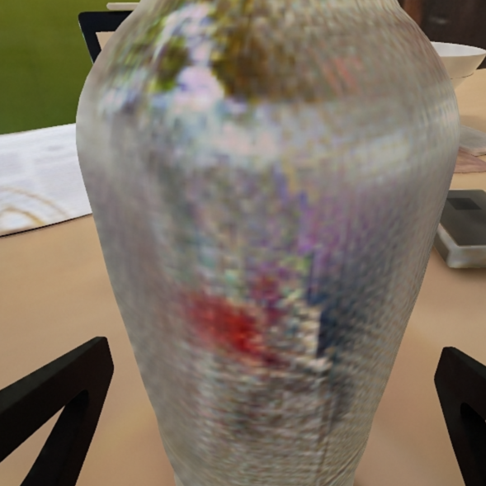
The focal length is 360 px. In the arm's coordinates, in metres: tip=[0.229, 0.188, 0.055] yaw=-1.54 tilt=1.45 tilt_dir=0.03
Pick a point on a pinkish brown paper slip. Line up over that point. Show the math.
Pinkish brown paper slip: at (479, 165)
Spot straight below the gripper: (269, 467)
Gap right in the image ≈ 0.238 m
Gap up in the image ≈ 0.330 m
Image right, in the arm's axes = (cos(yaw), sin(yaw)) = (cos(-1.54), sin(-1.54)) = (0.031, -1.000)
Image up, in the arm's axes = (-sin(yaw), cos(yaw)) = (1.000, 0.031)
Move = gap right · image right + gap up · image up = 0.238 · (0.031, -1.000) + 0.330 · (1.000, 0.031) = (0.337, -0.228) m
New position = tip + move = (0.229, 0.188) + (0.337, -0.228) = (0.566, -0.040) m
Length of the move = √(0.337² + (-0.228)²) = 0.407 m
Lined up to begin with (within 0.02 m)? 0.407 ≥ 0.02, so no
